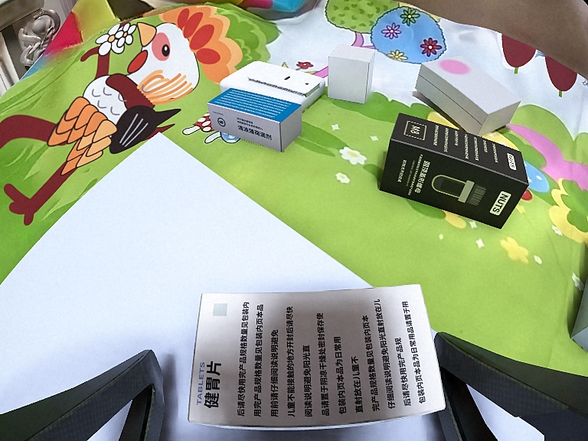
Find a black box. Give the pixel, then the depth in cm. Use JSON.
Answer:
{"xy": [485, 186], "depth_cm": 14.7}

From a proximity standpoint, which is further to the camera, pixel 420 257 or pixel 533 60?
pixel 533 60

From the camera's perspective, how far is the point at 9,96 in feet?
0.565

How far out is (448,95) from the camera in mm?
227

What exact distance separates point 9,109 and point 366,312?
0.308m

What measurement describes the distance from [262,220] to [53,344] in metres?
0.129

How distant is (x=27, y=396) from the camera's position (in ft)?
0.295

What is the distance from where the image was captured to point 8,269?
14.9cm

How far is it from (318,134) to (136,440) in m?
0.217

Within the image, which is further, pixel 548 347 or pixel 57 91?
pixel 57 91

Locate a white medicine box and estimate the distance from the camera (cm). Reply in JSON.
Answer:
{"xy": [374, 347], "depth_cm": 7.5}

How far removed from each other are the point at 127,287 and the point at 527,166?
0.297 meters

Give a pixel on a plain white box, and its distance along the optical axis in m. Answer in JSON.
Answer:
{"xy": [348, 83], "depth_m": 0.246}

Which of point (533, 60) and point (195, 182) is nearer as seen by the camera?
point (195, 182)

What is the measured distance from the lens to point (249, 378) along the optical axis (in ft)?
0.231

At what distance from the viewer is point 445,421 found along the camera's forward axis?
0.246ft

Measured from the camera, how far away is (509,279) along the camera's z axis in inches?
5.48

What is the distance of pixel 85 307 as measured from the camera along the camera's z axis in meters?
0.124

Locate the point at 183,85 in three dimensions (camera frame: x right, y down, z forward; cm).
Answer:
(-10.7, -13.1, 26.3)

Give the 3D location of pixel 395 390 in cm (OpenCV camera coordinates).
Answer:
(2.6, 4.3, 6.6)
